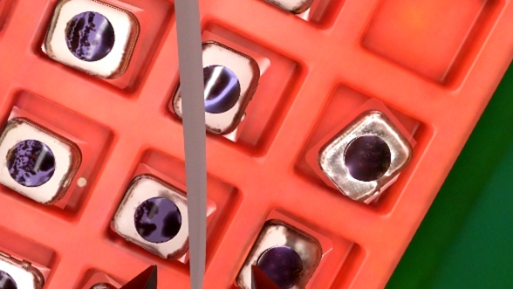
Quick one: depth of the watch at x=0, y=277? (in inches) Format: JSON
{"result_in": 12.8}
Quick one: depth of the surface at x=429, y=220? (in inches) Format: JSON
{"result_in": 13.8}
Quick one: depth of the surface at x=461, y=132? (in inches) Format: JSON
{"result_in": 12.4}
Test item: indicate whether the watch at x=0, y=277 is located left or right of the gripper. Format: JSON
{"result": "left"}
Test item: indicate whether the surface at x=429, y=220 is located left or right of the gripper. Format: JSON
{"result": "right"}
Give the horizontal offset in the image from the fingertips to the surface at x=461, y=132. (in inches) Format: JSON Count right as positive.
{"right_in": 5.1}
